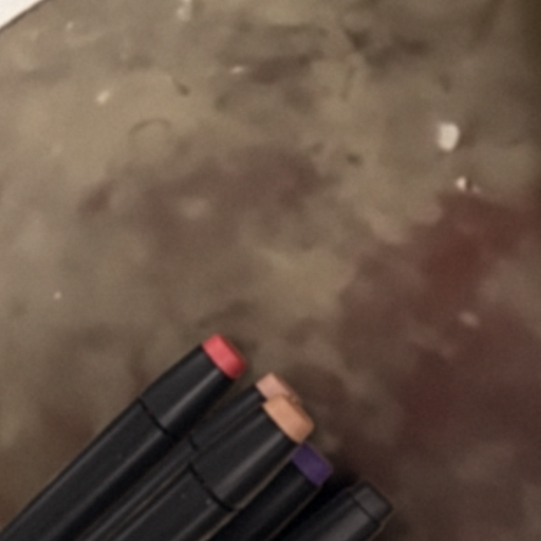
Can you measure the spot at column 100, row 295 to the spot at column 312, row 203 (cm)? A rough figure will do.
7 centimetres
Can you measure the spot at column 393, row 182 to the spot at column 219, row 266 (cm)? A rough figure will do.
6 centimetres
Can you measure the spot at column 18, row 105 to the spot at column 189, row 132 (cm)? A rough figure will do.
7 centimetres
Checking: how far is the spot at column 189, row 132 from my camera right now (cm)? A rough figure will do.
21 centimetres
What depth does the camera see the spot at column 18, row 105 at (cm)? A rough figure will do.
23 centimetres
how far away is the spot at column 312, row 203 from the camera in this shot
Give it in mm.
192 millimetres
